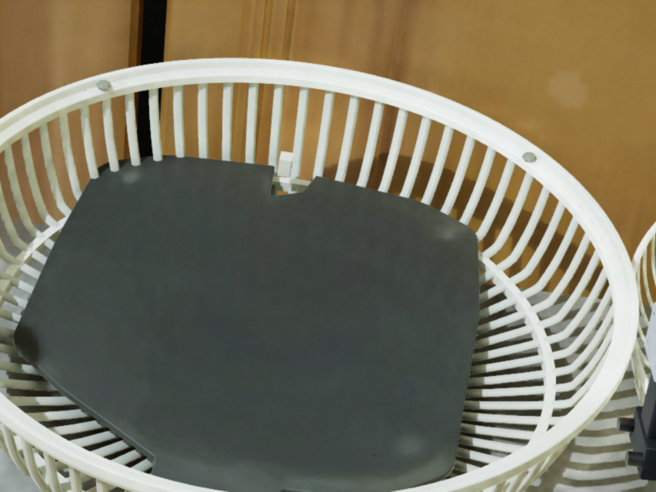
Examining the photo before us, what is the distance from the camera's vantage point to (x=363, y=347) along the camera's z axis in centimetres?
64.3

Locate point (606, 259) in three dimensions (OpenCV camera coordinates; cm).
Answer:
(10.0, 0.5, 64.2)

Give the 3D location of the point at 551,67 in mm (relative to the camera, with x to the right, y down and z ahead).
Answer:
(93, -75, 748)

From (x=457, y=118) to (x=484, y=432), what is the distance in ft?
0.448

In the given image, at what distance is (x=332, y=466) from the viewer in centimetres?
59.5

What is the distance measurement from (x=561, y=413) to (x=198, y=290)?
142mm

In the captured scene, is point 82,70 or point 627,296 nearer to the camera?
point 627,296

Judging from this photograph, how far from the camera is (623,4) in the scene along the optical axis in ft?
2.387

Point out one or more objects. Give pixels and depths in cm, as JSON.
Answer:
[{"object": "dark flat plate", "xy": [268, 347], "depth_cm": 63.7}]

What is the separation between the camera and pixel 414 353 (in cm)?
64.4

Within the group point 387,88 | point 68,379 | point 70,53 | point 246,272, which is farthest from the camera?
point 70,53

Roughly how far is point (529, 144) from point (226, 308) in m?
0.136

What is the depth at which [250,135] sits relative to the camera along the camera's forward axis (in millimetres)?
725

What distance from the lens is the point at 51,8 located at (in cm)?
74.9

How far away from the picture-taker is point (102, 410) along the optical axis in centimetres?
60.1

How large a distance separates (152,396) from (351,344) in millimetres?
78

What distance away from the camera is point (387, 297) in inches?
26.23

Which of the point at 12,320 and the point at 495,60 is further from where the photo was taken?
the point at 495,60
